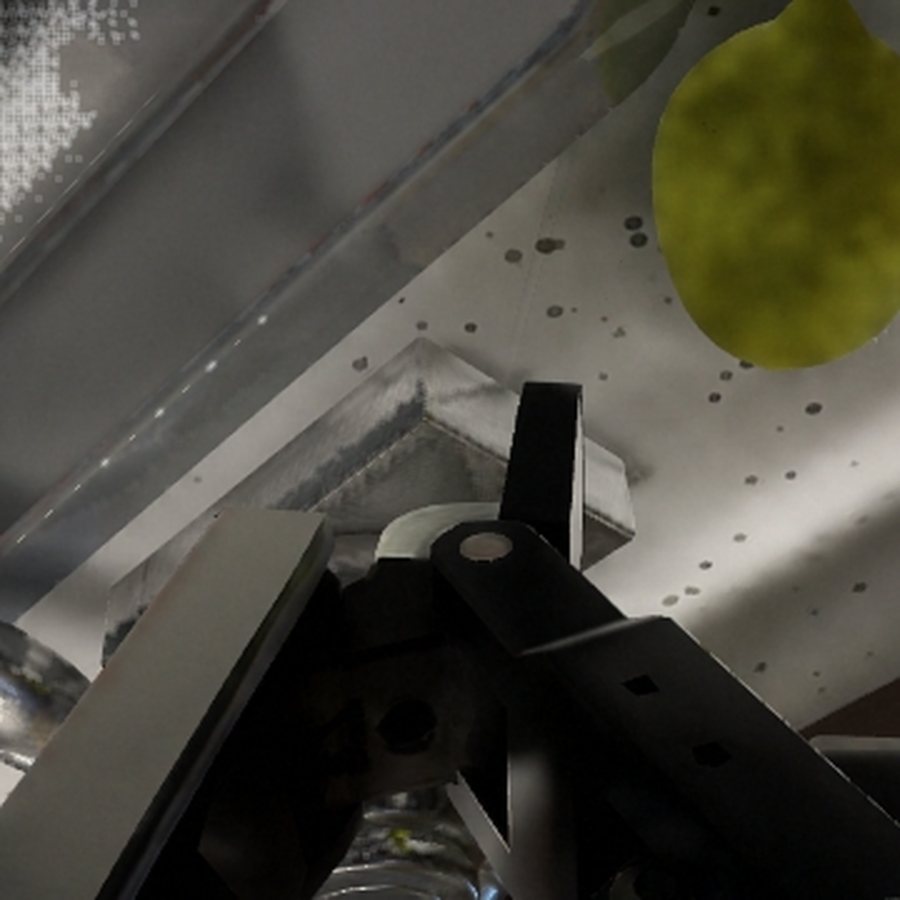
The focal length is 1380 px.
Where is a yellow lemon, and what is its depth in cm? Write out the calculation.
Pixel: (808, 271)
Edge pixels: (708, 52), (889, 324)
Size in the image = sqrt((889 - 708)^2 + (324 - 52)^2) = 327 px
True size ≈ 4.3 cm
Distance = focal length * true size / size in the image = 1380 * 4.3 / 327 = 18.1 cm
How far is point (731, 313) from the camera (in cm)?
18.1
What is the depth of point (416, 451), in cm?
22.0
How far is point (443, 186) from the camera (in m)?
0.201
